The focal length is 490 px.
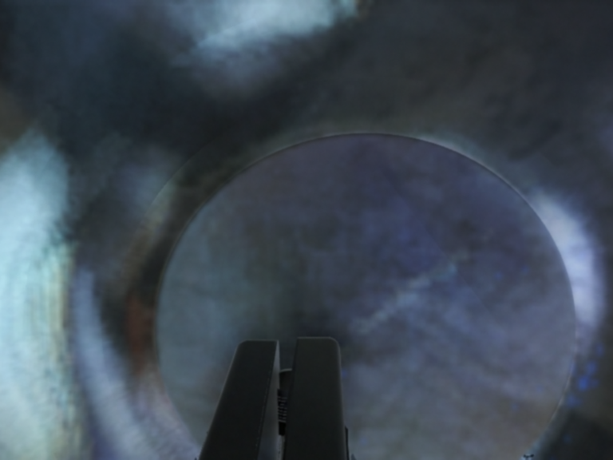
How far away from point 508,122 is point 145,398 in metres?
0.084

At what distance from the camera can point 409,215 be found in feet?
0.283

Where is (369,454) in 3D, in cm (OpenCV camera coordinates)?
(1.3, 4.5, 9.8)

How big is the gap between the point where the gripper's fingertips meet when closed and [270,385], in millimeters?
19

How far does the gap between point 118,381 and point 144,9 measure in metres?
0.067

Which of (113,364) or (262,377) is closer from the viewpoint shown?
(262,377)

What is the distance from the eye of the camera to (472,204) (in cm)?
8.5

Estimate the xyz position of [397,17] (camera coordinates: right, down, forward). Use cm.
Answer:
(1.4, -3.2, 7.2)

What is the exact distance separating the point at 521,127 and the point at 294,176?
1.53 inches

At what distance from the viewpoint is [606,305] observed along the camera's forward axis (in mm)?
87

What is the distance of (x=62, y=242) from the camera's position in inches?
3.31

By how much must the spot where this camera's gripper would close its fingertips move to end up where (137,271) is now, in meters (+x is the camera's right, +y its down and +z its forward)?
(-0.028, -0.021, 0.008)

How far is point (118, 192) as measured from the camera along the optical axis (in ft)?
0.277

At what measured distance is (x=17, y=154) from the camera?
0.074 metres

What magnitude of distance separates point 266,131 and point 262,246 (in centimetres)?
2.1

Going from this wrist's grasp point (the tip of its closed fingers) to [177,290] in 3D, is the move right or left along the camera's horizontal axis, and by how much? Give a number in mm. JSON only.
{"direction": "left", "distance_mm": 22}

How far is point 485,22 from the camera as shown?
7.1 cm

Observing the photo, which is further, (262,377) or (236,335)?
(236,335)

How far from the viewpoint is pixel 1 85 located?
6.7 centimetres

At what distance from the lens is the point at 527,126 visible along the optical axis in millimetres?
79

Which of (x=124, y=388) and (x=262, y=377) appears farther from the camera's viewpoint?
(x=124, y=388)

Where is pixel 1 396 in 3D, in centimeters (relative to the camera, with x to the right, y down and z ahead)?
(-5.2, 2.9, 8.5)

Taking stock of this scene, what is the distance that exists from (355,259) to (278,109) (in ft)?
0.097

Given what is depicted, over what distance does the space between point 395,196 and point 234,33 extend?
37 mm
